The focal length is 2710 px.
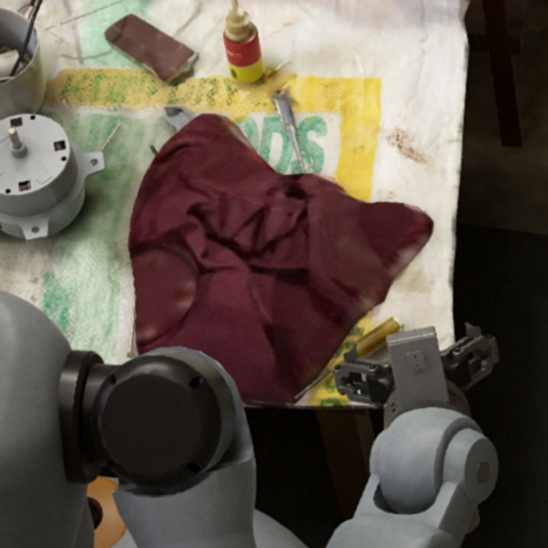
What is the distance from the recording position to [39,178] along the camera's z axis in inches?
105.85

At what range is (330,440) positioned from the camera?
2.764 metres

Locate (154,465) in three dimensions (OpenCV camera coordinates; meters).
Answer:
(-0.089, 0.143, 2.024)

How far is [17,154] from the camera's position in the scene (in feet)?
8.850

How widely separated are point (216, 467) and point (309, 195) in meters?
0.664

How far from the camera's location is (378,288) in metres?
2.650

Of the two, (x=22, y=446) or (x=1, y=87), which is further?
(x=1, y=87)

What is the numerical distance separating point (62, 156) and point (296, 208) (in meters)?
0.240

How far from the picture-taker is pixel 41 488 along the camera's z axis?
6.668 feet

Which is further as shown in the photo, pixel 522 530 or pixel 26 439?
pixel 522 530

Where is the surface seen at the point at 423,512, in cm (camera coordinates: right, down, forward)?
(12.0, 19.2, 218.7)

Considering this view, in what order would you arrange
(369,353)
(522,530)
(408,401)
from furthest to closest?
(522,530) > (369,353) > (408,401)

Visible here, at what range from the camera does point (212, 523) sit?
6.677 ft

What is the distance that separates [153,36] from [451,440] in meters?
0.820

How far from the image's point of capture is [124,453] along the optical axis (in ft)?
6.653

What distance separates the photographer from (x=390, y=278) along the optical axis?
2.658 m

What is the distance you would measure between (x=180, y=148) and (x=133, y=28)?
0.615 ft
